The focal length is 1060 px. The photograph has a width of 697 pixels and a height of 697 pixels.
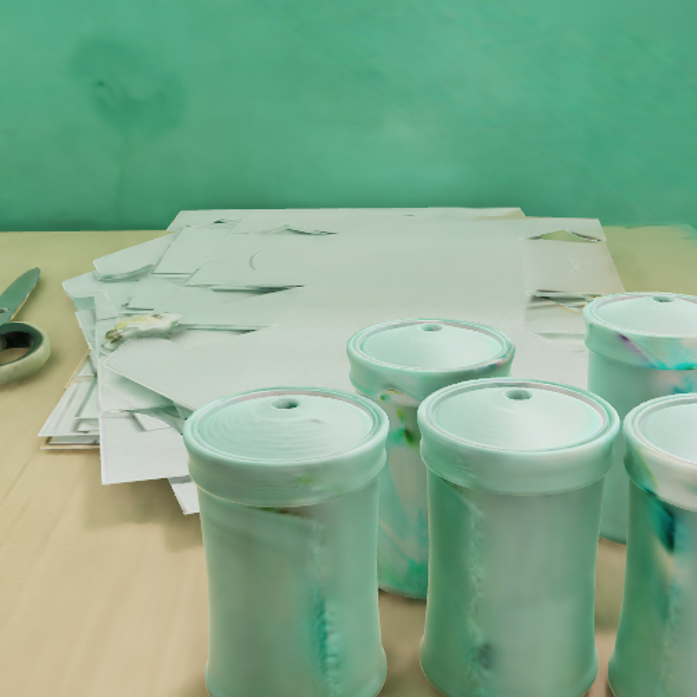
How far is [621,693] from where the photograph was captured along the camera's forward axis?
0.279m

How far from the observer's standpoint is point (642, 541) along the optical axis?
0.263 metres

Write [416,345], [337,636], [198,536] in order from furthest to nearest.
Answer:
1. [198,536]
2. [416,345]
3. [337,636]

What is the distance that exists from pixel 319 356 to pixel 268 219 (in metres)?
0.293

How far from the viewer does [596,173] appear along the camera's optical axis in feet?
2.685

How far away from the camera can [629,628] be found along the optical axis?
10.79 inches

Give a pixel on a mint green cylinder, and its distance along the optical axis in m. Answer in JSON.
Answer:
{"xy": [291, 653], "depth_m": 0.268}

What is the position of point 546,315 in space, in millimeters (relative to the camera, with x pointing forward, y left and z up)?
(533, -100, 17)

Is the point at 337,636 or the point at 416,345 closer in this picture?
the point at 337,636

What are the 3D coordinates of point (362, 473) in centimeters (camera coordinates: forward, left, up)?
(25.9, -0.4, -3.0)

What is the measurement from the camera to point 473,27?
783 mm

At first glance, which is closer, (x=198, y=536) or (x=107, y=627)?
(x=107, y=627)

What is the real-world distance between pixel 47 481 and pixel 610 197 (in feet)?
1.791

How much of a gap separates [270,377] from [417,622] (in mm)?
163

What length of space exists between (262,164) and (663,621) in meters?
0.610

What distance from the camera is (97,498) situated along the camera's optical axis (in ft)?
1.322

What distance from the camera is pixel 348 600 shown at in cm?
27.0

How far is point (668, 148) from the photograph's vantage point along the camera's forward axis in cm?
81.2
